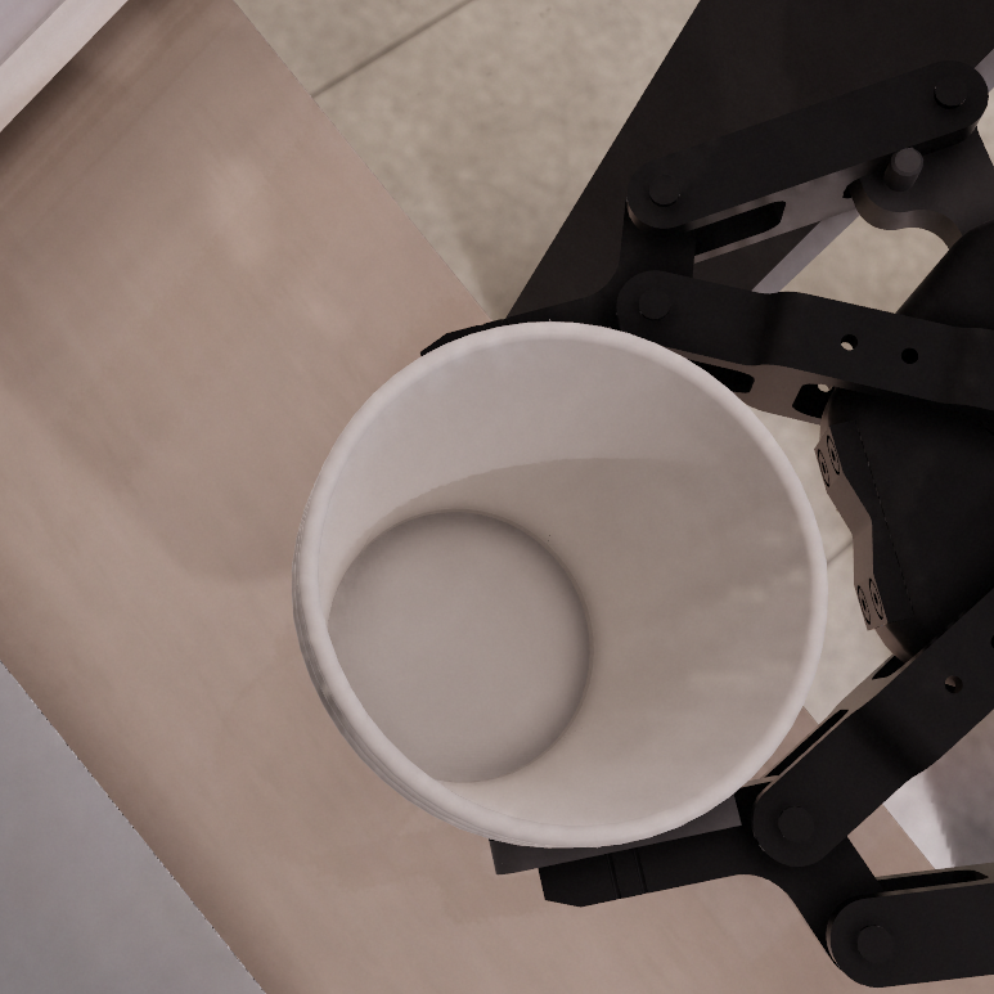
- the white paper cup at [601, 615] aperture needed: 2.9 inches
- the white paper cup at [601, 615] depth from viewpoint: 10.9 inches
